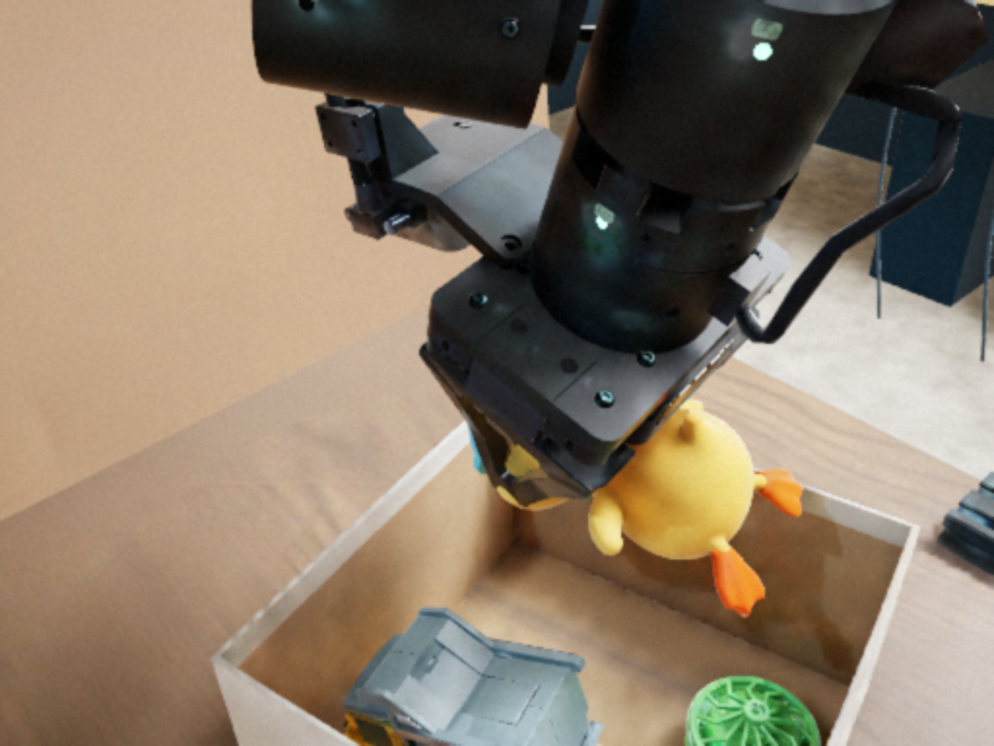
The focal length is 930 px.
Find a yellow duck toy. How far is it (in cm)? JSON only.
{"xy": [711, 474], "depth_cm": 29.1}
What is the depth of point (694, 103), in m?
0.190
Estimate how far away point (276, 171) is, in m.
0.551
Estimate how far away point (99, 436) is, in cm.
53.9
